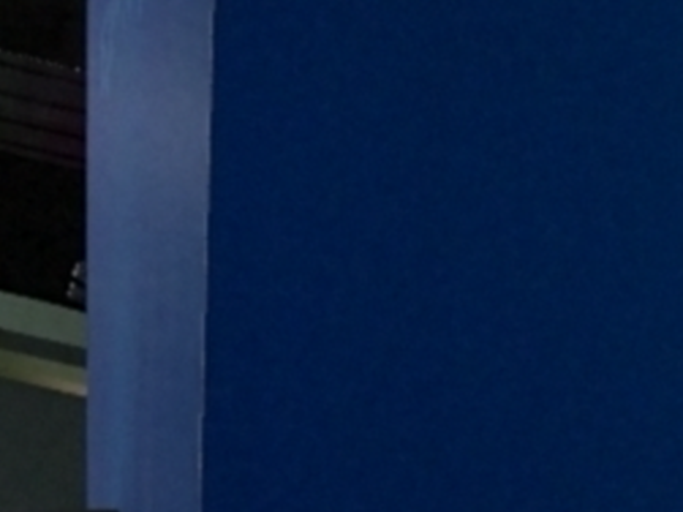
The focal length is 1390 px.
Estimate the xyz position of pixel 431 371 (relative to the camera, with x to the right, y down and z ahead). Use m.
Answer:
(0.003, 0.004, 0.053)

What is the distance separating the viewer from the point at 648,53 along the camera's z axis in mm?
55

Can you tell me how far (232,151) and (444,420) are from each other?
0.041ft

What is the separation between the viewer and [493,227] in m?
0.054

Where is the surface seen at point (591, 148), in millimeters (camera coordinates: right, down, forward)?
(9, -4, 55)

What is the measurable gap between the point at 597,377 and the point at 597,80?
0.44 inches

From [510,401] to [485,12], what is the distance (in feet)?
0.048

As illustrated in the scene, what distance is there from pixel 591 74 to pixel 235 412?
19 millimetres

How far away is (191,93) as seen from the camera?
0.188ft

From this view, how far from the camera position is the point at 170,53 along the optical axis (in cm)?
6.6

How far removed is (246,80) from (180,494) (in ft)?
0.056

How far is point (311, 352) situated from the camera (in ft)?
0.171

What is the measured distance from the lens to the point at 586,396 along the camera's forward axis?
0.177 ft

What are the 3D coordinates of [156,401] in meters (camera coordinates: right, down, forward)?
(-0.009, 0.007, 0.067)

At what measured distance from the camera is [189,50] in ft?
0.193

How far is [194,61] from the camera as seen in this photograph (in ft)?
0.186

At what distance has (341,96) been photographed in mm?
53
